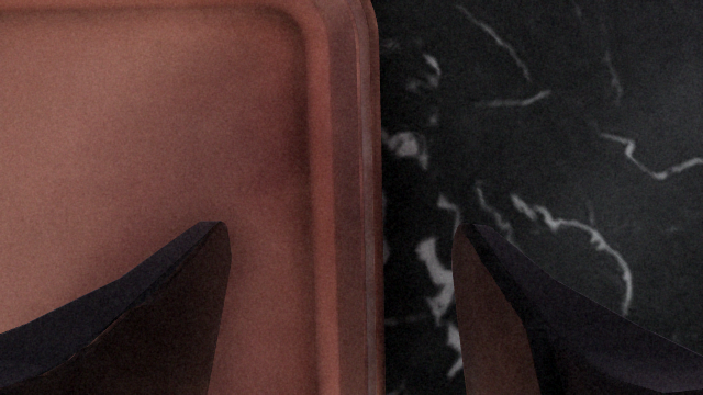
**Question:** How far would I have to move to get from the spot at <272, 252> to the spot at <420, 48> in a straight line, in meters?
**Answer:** 0.057 m

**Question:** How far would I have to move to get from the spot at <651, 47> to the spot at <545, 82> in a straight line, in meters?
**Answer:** 0.025 m

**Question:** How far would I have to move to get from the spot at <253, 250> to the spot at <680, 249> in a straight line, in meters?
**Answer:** 0.102 m

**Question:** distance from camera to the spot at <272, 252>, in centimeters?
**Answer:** 16.8 cm

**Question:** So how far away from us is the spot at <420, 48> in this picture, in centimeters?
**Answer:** 17.6 cm

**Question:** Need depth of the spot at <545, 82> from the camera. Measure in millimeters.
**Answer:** 177 mm

